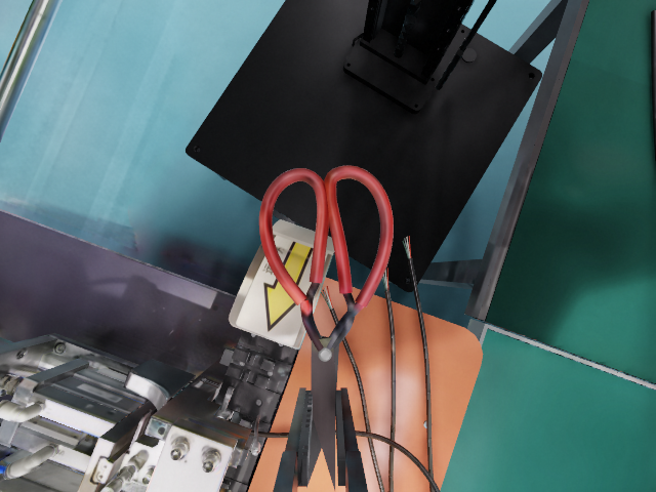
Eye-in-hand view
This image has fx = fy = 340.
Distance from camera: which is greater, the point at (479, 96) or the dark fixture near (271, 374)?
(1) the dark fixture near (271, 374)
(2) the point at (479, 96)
(2)

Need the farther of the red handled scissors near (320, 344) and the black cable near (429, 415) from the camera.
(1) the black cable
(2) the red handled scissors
(1)

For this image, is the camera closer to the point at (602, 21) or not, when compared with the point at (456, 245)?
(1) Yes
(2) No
(1)

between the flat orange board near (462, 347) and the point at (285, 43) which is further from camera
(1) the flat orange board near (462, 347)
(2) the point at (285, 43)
(2)

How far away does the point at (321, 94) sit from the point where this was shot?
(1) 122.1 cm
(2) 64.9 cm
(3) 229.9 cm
(2)

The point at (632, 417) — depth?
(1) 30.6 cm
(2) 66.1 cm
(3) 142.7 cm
(1)

